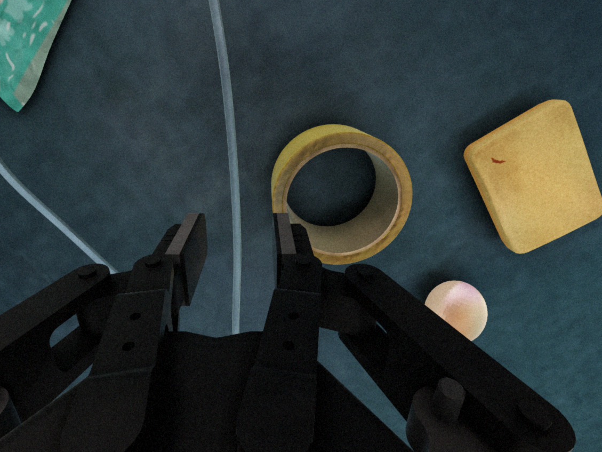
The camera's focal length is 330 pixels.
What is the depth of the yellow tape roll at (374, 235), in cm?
25.3
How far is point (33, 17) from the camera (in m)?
0.235
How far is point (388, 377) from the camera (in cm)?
8.8
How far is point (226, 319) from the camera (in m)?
0.341
